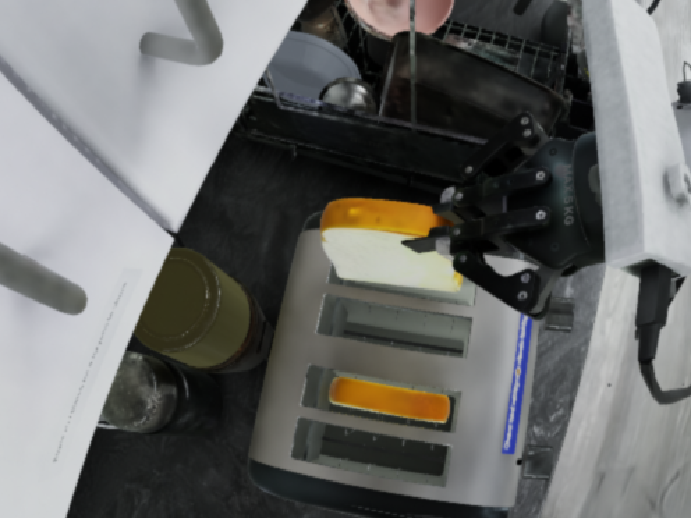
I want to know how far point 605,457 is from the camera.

130.0 centimetres

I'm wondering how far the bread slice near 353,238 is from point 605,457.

132.7 centimetres

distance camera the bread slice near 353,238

36.0 centimetres

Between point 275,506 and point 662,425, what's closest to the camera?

point 275,506

